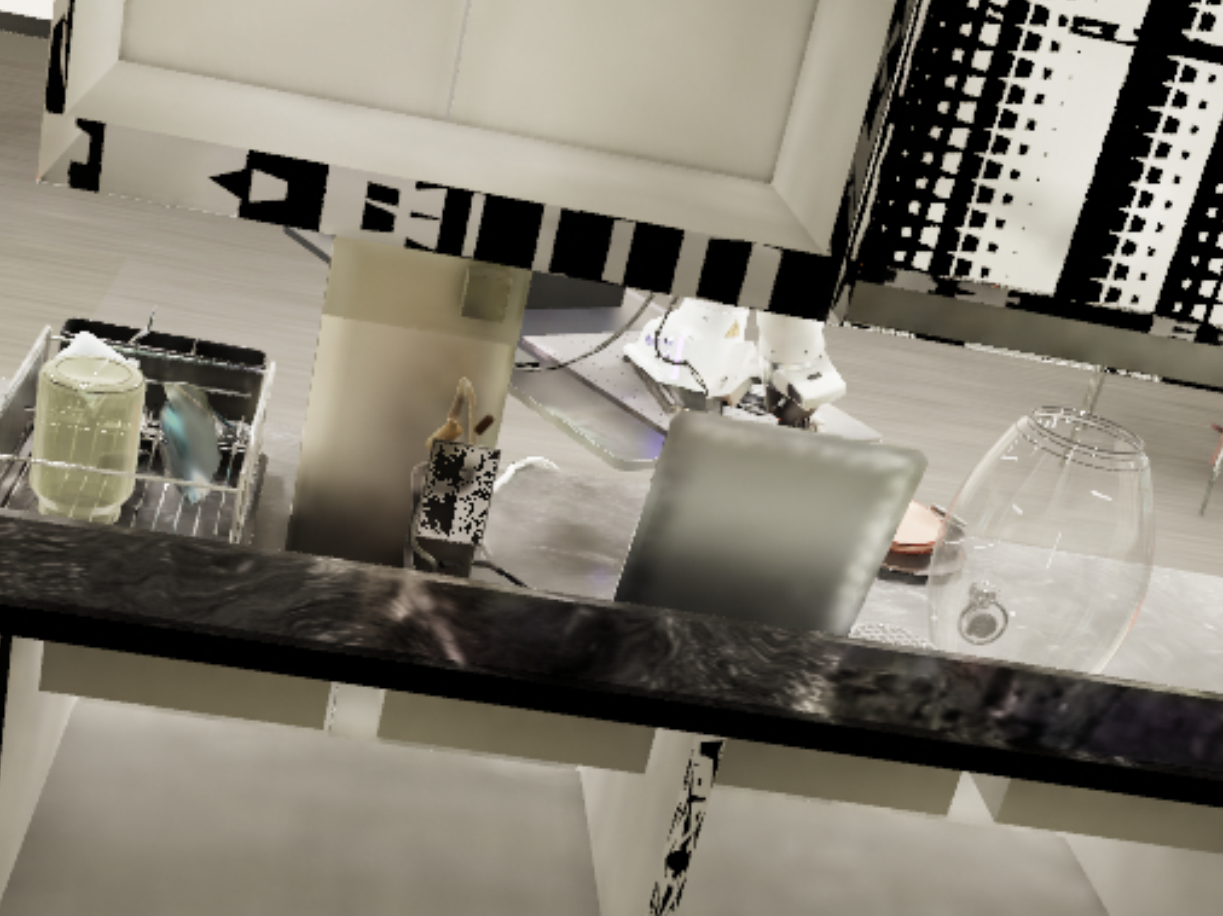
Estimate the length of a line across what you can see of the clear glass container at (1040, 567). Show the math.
True span ≈ 31.3 cm
Edge pixels: (1026, 664), (1065, 406)
Span in the image = √((1065 - 1026)² + (664 - 406)²) = 261 px
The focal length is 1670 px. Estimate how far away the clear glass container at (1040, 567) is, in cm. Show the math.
Depth = focal length × true span / span in the image = 1670 × 31.3 / 261 = 200.3 cm
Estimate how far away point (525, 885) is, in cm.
225.5
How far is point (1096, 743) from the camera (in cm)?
194.6
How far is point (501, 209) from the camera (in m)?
1.642
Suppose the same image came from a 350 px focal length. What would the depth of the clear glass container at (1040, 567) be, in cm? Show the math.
Depth = focal length × true span / span in the image = 350 × 31.3 / 261 = 42.0 cm
